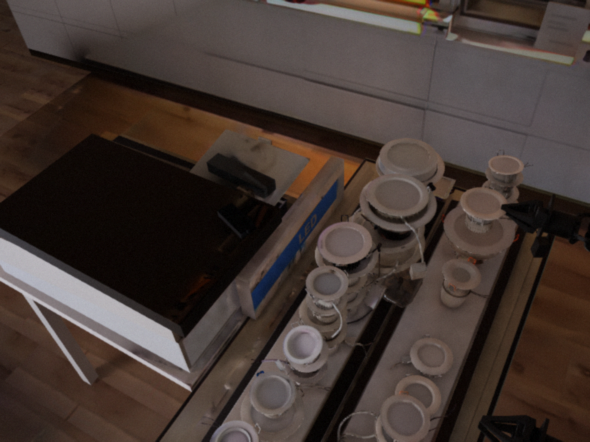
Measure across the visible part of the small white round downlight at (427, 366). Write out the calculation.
Physical size ≈ 8.7 cm
Edge pixels: (410, 350), (439, 377)
Size in the image = √((439 - 410)² + (377 - 350)²) = 40 px
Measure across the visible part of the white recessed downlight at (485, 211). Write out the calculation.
Physical size ≈ 10.6 cm
Edge pixels: (479, 187), (490, 230)
Size in the image = √((490 - 479)² + (230 - 187)²) = 44 px
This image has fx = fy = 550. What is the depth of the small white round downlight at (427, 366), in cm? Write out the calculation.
Depth = focal length · physical size / size in the image = 550 · 8.7 / 40 = 119.6 cm
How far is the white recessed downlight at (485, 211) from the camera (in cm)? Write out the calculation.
Depth = focal length · physical size / size in the image = 550 · 10.6 / 44 = 132.5 cm
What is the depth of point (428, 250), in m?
1.547
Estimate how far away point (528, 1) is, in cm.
245.4
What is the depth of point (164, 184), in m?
1.389
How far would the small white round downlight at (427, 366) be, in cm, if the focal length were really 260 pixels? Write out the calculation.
Depth = focal length · physical size / size in the image = 260 · 8.7 / 40 = 56.5 cm
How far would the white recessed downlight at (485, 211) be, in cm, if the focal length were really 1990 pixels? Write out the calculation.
Depth = focal length · physical size / size in the image = 1990 · 10.6 / 44 = 479.4 cm
